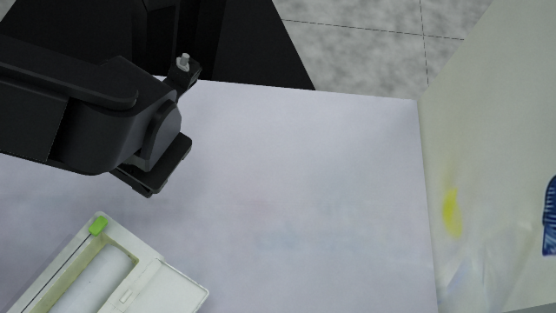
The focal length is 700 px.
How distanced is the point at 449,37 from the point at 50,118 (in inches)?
65.41

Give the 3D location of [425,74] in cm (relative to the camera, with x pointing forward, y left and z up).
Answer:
(194.3, -40.9, 22.8)

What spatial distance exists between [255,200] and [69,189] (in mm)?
233

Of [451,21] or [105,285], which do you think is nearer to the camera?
[105,285]

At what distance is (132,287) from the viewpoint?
29.96 inches

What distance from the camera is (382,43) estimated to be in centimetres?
195.8

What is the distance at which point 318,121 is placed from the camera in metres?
0.967

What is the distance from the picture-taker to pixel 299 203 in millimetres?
912

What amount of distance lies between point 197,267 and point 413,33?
4.363 ft

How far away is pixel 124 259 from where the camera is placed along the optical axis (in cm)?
78.1

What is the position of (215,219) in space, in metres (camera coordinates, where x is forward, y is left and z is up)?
(0.883, 0.078, -0.080)

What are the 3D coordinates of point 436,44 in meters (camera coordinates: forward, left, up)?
(1.991, -0.452, 0.318)

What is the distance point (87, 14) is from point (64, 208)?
79.1 cm

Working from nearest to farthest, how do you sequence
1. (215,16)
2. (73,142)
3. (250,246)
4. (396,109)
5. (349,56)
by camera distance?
(73,142)
(250,246)
(396,109)
(215,16)
(349,56)

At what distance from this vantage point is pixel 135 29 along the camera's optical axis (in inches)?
50.85

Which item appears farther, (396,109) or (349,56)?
(349,56)

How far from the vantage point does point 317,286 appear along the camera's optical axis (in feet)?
2.862

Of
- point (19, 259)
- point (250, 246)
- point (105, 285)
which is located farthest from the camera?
point (250, 246)

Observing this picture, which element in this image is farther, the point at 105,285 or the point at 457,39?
the point at 457,39

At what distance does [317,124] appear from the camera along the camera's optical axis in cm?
96.5

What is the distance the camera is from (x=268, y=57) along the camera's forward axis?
1.573m

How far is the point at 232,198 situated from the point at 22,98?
42.3 centimetres

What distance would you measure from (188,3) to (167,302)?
65.9 cm
